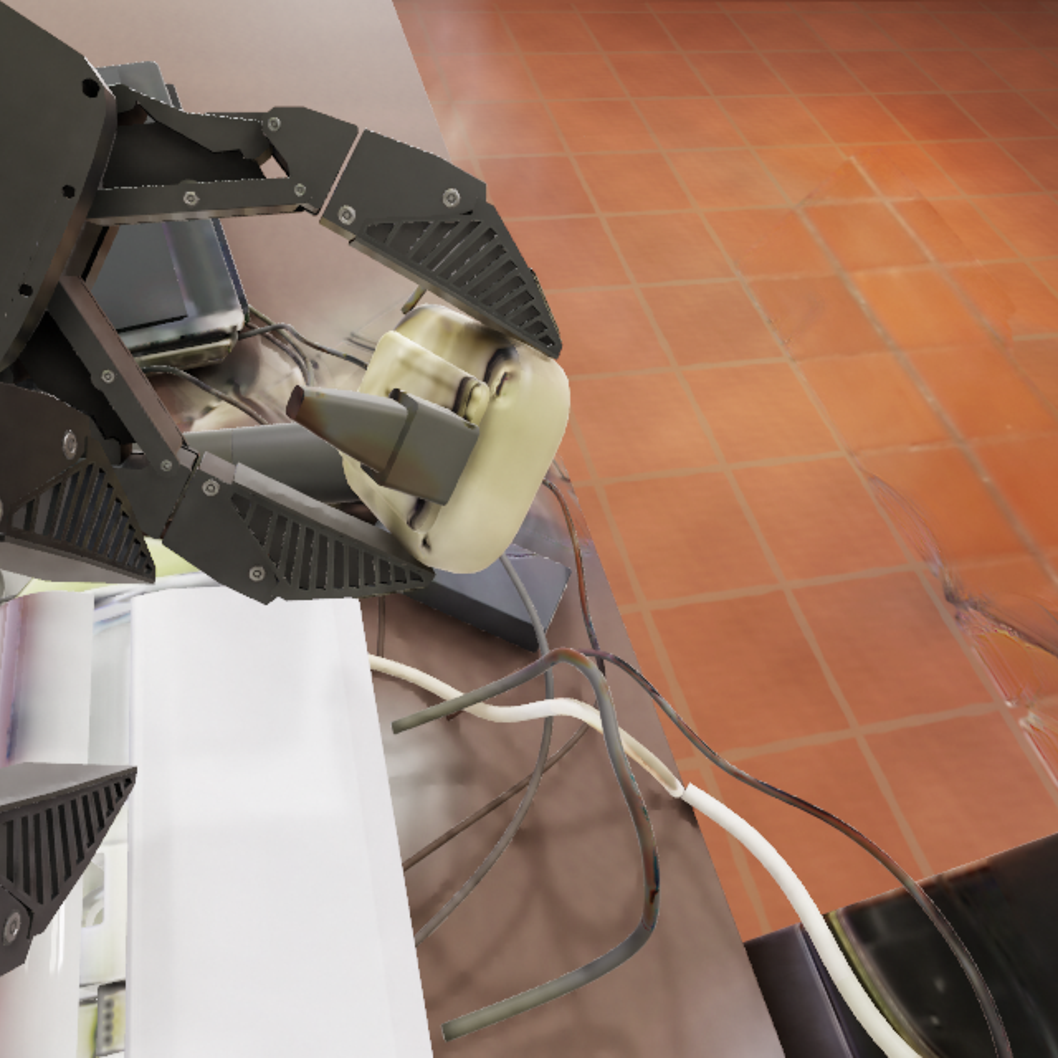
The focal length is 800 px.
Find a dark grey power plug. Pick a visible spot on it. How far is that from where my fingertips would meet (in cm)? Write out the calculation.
Where the fingertips would meet: at (93, 671), depth ≈ 19.5 cm
Dark grey power plug: at (419, 442), depth ≈ 21.0 cm
Ahead = object depth - fingertip depth = 21.0 - 19.5 = 1.5 cm
Right of the fingertips ≈ 7.9 cm
Down from the fingertips ≈ -5.8 cm
Straight-line distance = √(ahead² + right² + down²) = √(1.5² + 7.9² + (-5.8)²) = 9.9 cm
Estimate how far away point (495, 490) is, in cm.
22.2
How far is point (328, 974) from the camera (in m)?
0.244
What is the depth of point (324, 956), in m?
0.247
